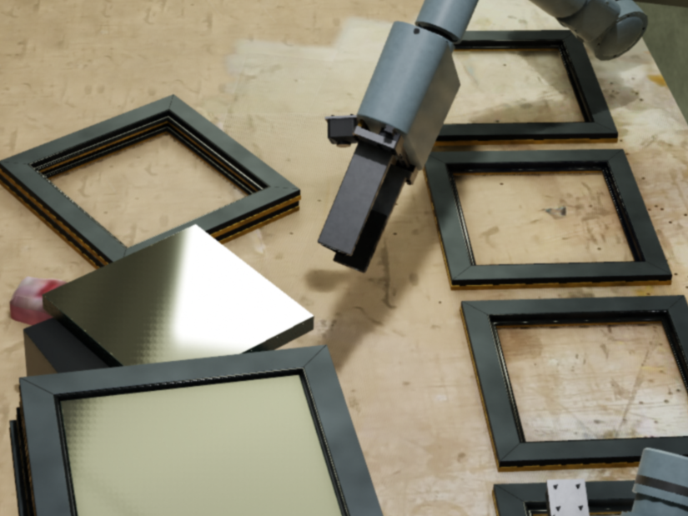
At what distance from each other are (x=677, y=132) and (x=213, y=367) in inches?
33.18

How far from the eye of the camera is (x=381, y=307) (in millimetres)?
1658

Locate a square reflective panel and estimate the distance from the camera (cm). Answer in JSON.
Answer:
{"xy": [215, 308], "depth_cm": 150.5}

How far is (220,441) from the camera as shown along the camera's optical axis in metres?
1.171

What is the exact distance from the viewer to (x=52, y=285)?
1.619 m

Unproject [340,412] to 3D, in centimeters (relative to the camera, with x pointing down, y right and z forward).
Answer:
(10.1, -0.2, 119.4)

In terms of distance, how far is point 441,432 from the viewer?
1.530 meters

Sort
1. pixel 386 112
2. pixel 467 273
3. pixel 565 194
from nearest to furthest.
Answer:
pixel 386 112 < pixel 467 273 < pixel 565 194

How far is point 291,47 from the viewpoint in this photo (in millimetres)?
2009

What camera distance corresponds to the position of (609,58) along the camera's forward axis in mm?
1859

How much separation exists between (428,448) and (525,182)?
0.407 meters

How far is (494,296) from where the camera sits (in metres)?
1.679

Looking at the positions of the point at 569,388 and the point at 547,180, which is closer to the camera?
the point at 569,388

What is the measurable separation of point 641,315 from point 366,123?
0.352m

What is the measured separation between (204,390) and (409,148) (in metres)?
0.368

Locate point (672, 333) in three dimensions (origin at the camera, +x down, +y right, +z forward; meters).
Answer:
(0.068, 0.296, 1.634)

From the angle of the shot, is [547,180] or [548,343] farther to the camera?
[547,180]

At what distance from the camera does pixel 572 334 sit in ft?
5.381
